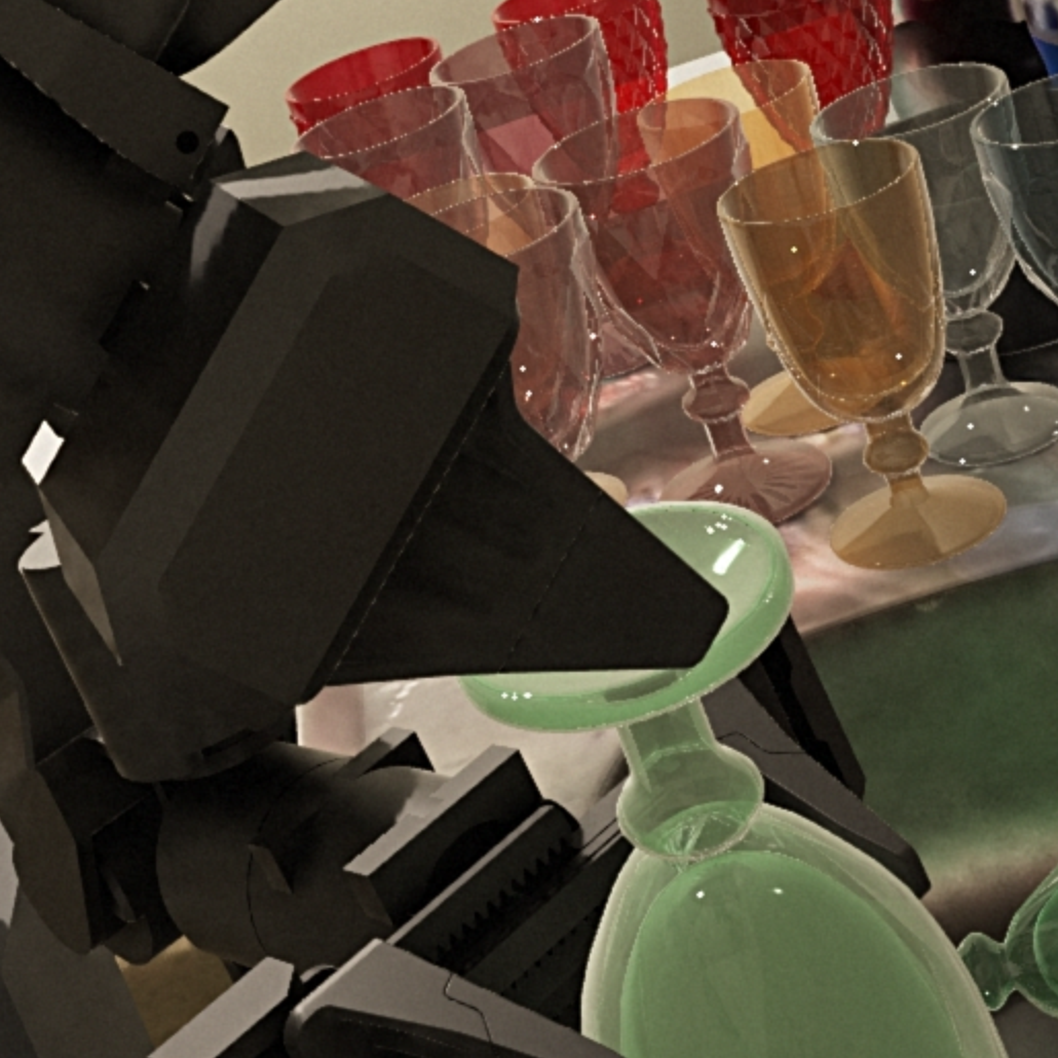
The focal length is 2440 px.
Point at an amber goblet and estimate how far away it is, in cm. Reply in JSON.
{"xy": [839, 323], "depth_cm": 92.0}
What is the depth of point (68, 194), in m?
0.326
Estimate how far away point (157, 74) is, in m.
0.324
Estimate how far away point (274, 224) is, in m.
0.274
